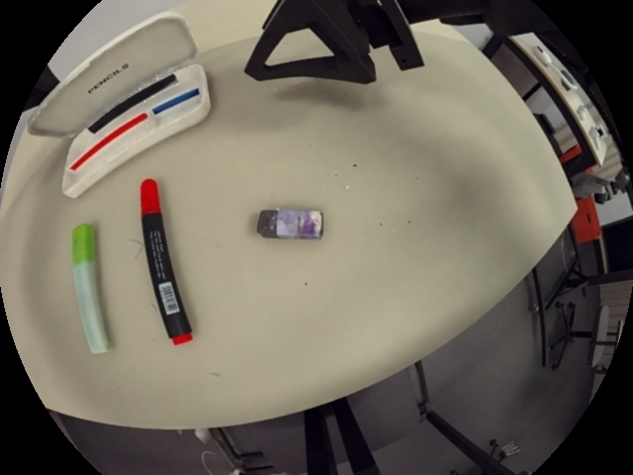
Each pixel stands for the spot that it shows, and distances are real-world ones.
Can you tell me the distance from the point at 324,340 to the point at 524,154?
13.63 inches

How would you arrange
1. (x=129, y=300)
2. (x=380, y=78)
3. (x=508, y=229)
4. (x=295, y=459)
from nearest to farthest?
(x=129, y=300) → (x=508, y=229) → (x=380, y=78) → (x=295, y=459)

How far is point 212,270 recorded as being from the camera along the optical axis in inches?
5.48

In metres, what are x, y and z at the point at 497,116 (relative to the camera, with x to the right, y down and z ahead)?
(0.258, -0.173, 0.204)

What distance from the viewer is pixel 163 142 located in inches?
6.18

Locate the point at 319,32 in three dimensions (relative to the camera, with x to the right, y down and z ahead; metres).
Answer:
(0.002, -0.097, 0.072)

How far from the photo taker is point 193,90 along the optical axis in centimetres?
15.3

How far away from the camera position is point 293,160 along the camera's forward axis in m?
0.160

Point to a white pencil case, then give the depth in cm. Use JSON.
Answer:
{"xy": [149, 93], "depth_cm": 16.0}

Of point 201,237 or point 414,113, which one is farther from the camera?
point 414,113

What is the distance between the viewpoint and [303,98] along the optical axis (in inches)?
6.88

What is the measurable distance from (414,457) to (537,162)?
150.6 centimetres

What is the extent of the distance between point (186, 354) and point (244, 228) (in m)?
0.104

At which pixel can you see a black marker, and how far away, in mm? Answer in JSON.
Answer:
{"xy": [163, 292], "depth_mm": 116}

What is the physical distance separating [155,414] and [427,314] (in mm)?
242

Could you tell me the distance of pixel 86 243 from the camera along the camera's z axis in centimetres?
11.7

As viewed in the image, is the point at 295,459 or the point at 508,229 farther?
the point at 295,459

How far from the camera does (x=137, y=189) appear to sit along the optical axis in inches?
5.76

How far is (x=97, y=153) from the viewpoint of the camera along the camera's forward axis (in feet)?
0.472
